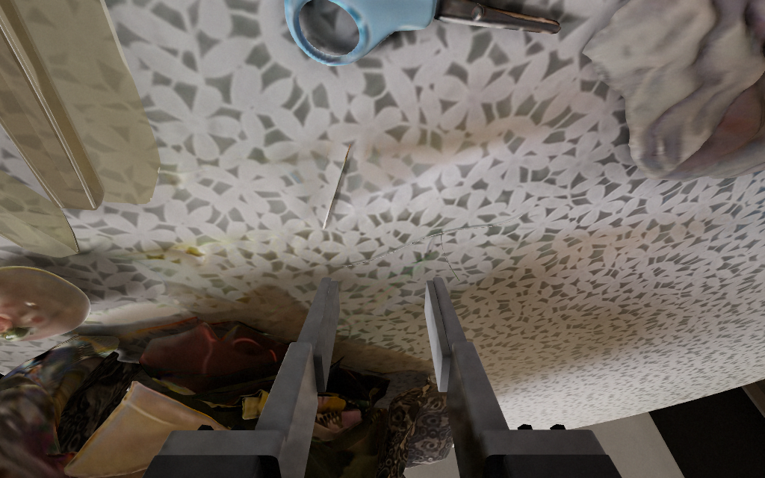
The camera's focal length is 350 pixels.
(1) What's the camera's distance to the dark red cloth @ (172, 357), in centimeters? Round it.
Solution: 25 cm from the camera.
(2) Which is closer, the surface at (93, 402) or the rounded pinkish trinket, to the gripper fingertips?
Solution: Closer one's the rounded pinkish trinket.
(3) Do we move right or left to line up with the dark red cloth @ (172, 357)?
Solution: My answer: left.
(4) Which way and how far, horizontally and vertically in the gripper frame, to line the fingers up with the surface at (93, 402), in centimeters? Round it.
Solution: The alignment correction needed for the surface at (93, 402) in the gripper frame is 22 cm to the left and 13 cm down.
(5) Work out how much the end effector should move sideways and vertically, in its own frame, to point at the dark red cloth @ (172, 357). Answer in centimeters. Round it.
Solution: Move the gripper 15 cm to the left and 8 cm down.
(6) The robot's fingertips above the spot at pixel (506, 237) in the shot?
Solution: No.
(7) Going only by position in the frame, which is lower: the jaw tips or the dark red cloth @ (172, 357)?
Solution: The dark red cloth @ (172, 357) is lower in the frame.
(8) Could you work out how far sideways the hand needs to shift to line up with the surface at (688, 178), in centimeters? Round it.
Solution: Best guess: 17 cm to the right.
